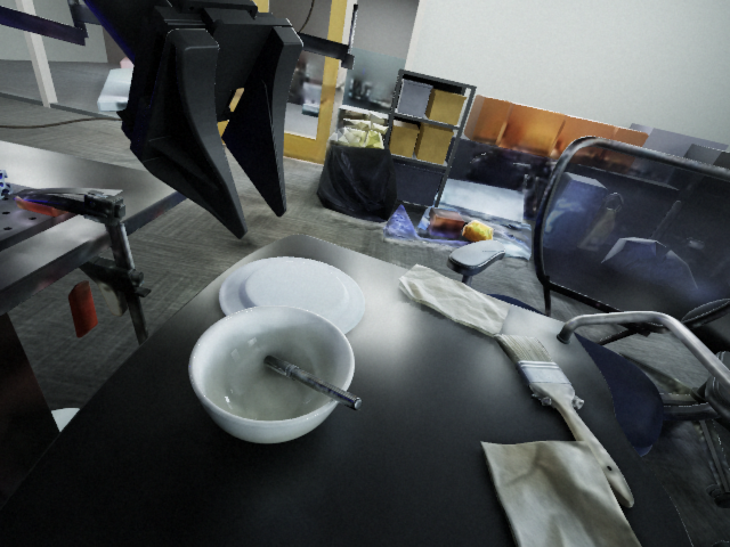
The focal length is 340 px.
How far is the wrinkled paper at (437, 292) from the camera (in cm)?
49.6
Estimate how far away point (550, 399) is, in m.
0.378
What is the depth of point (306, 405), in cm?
31.1
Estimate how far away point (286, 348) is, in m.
0.347
